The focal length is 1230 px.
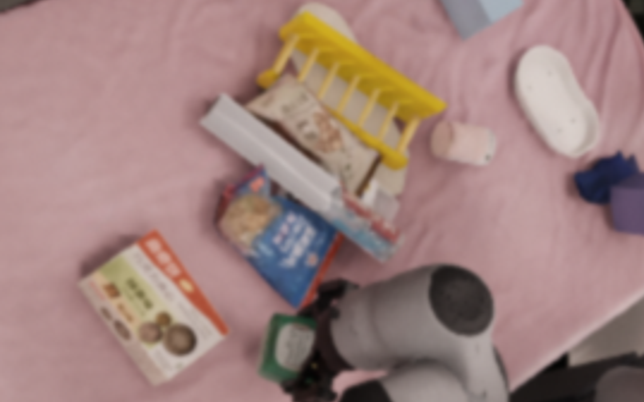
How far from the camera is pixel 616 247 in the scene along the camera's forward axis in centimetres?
180.9

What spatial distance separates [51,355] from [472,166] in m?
0.66

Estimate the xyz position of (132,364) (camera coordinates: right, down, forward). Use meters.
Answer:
(-0.216, 0.187, 1.400)

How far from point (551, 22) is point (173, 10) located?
0.61m

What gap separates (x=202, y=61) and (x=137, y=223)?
0.769 ft

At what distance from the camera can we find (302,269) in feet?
4.98

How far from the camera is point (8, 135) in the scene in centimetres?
140.4

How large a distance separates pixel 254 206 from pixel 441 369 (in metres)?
0.42

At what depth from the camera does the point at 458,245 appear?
1.67 m

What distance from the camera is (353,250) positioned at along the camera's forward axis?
1.59 m

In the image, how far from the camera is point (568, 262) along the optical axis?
1757mm

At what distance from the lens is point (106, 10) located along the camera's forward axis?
4.943 ft

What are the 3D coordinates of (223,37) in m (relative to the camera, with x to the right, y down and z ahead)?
(-0.124, -0.206, 1.577)

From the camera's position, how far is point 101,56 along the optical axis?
1.49 m

